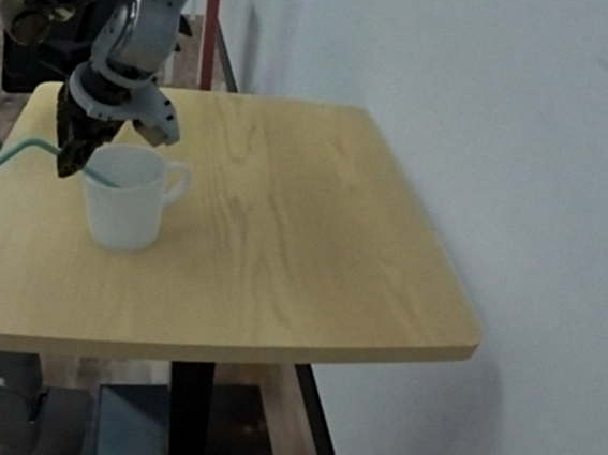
**Question:** From the camera, how far is the spot at pixel [319, 425]?
**Answer:** Around 1.27 m.

**Question:** Say which is more distant from the camera: the spot at pixel [57, 79] or the white cup at [141, 211].
**Answer:** The spot at pixel [57, 79], it's more distant.

**Question:** How much deeper does the spot at pixel [206, 87] sit in the image than the spot at pixel [103, 84]?
**Answer:** Just about 1.41 m.

**Question:** How far is the spot at pixel [164, 0] from where the picture was taken?
**Answer:** About 0.44 m.

**Question:** Give me the depth of the spot at pixel [211, 50].
**Answer:** 1.79 m from the camera.

**Question:** How far is the white cup at [141, 211] located from the spot at pixel [59, 402]?
**Answer:** My estimate is 0.85 m.

**Question:** How far does the spot at pixel [211, 50] sit from the spot at pixel [164, 0]?
**Answer:** Straight line: 1.42 m.

